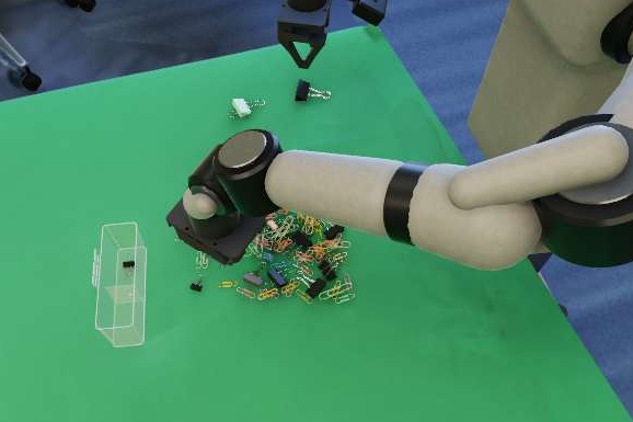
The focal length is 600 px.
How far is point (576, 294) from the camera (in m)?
1.622
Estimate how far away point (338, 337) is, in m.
0.776
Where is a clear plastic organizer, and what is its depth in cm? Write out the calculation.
Position in the image: (110, 278)
Endpoints: (117, 347), (120, 223)
Apparent size = √((120 − 117)² + (347 − 223)²) = 124 px
Actual size ≈ 16.1 cm
Depth = focal length × actual size / apparent size = 600 × 16.1 / 124 = 77.9 cm
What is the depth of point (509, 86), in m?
0.805
